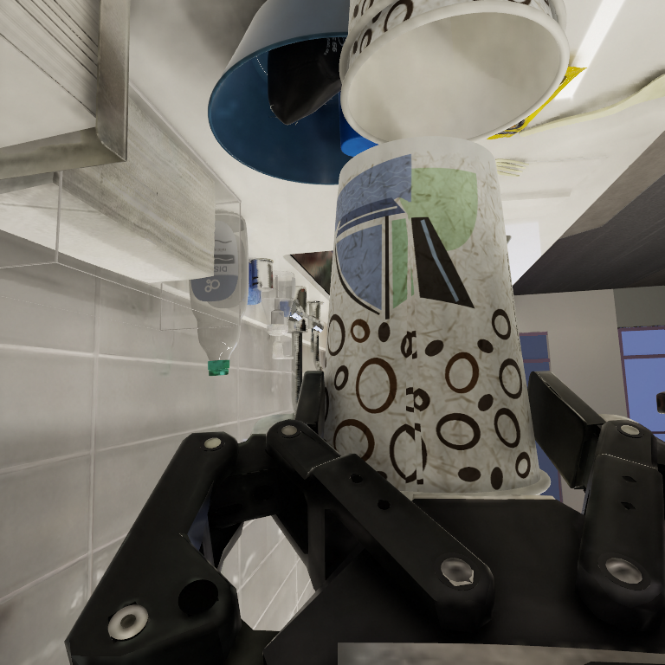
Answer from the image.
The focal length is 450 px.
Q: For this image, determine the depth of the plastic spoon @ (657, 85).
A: 38.4 cm
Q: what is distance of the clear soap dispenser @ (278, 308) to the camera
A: 93.5 cm
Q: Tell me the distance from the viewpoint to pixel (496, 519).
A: 9.0 cm
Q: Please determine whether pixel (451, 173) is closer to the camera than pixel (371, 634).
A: nope
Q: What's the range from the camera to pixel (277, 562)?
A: 106.8 cm
